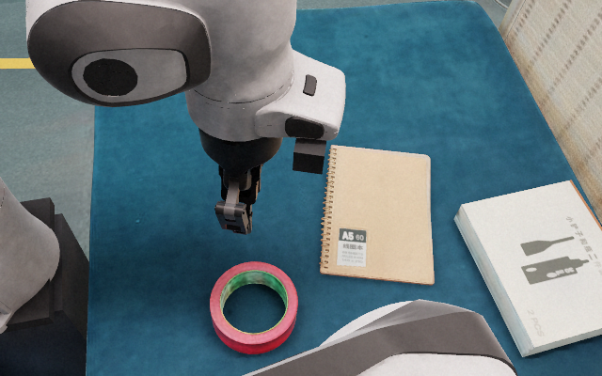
[INFO] depth to the surface at (403, 182) (inches): 31.8
[INFO] the surface at (479, 40) compared to the white cardboard box at (542, 261), nearer: white cardboard box at (542, 261)
[INFO] depth at the brown spiral notebook at (373, 222) (inches): 30.2
[INFO] the surface at (413, 255) camera depth (inches): 29.2
[INFO] the surface at (422, 350) camera range (inches): 7.7
[INFO] depth reading for the pink tape roll at (220, 288) (inches): 26.2
[INFO] the surface at (315, 90) camera depth (inches): 17.6
[INFO] which nearer the surface at (324, 211) vs the surface at (42, 54): surface at (42, 54)
